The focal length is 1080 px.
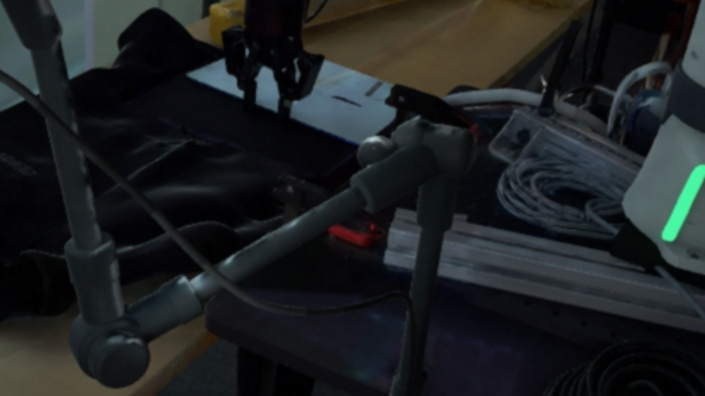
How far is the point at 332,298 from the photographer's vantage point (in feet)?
3.02

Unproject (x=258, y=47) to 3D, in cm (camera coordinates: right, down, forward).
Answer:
(-11.7, -18.7, 133.7)

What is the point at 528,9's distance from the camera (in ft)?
6.37

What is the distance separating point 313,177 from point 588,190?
1.074ft

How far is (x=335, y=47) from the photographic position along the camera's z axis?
167.9 cm

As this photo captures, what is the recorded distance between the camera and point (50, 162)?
3.972ft

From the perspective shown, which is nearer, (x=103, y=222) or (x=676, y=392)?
(x=676, y=392)

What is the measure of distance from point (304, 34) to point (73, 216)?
1181mm

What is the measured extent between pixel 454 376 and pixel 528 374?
62 mm

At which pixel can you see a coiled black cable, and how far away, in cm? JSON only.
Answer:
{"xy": [638, 367], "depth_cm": 83.2}

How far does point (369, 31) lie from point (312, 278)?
2.900ft

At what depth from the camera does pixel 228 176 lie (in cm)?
123.2

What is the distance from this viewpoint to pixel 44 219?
1123mm

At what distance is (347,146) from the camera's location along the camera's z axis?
135.0cm

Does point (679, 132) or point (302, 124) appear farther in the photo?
point (302, 124)

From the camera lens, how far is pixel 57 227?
1117 millimetres

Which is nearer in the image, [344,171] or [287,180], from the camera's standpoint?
[287,180]

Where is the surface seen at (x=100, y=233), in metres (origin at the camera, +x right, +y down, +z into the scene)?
(-0.135, 0.019, 0.576)

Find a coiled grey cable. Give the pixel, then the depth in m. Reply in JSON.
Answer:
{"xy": [550, 171], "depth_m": 1.113}
